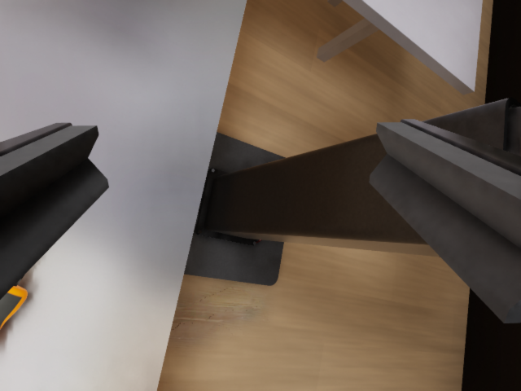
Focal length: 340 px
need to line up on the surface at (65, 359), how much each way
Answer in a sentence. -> The planar move that aligns the end effector with the surface at (65, 359) is 0.13 m to the left and 0.17 m down.
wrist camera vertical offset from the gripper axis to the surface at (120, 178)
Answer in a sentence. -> Measured in the wrist cam image, the surface at (120, 178)'s vertical distance from the end effector's aim line is 0.06 m down.
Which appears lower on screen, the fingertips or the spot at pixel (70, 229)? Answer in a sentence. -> The spot at pixel (70, 229) is lower in the picture.
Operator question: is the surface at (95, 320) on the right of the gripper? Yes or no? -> no
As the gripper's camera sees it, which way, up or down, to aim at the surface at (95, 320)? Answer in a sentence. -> In the wrist camera image, pointing straight at the surface at (95, 320) requires the gripper to move down.
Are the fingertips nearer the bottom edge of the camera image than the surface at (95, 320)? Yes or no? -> No.
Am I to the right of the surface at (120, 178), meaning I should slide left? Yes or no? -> yes
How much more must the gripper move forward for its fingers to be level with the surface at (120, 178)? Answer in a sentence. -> For the fingertips to be even with the surface at (120, 178), the arm must advance 0.14 m.
